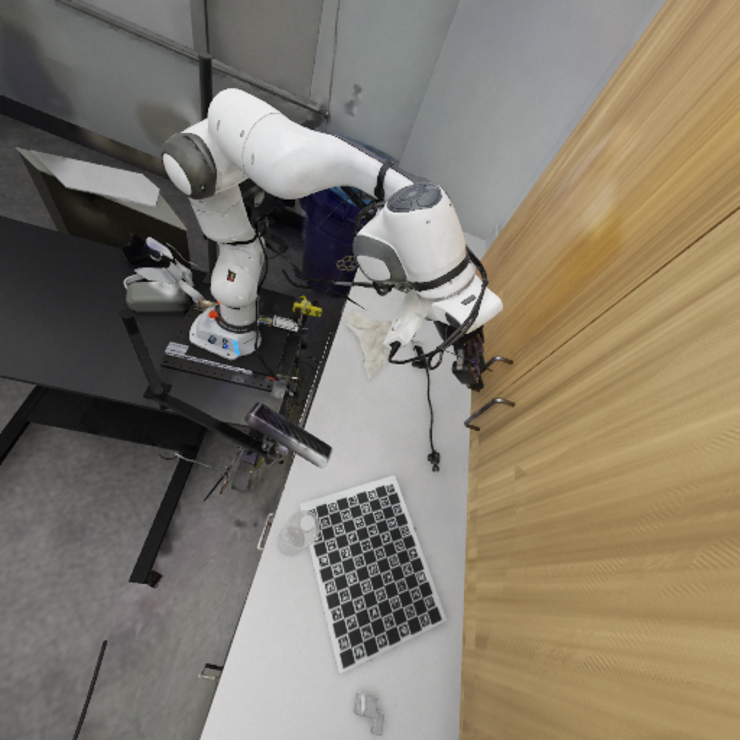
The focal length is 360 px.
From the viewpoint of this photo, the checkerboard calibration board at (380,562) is 96 centimetres away.
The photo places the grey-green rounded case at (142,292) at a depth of 116 centimetres.
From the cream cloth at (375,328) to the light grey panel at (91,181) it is 137 centimetres.
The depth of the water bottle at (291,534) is 72 centimetres.
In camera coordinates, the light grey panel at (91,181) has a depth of 151 centimetres.
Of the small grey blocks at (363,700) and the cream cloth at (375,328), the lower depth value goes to the small grey blocks.
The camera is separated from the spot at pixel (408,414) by 125 centimetres.
